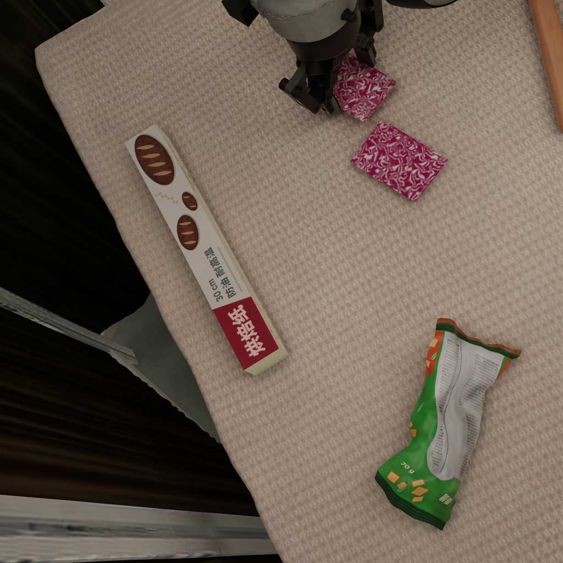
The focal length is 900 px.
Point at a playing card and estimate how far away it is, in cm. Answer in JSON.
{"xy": [416, 167], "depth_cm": 95.6}
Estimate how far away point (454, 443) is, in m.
0.82
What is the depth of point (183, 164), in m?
1.04
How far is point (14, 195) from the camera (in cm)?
124.5
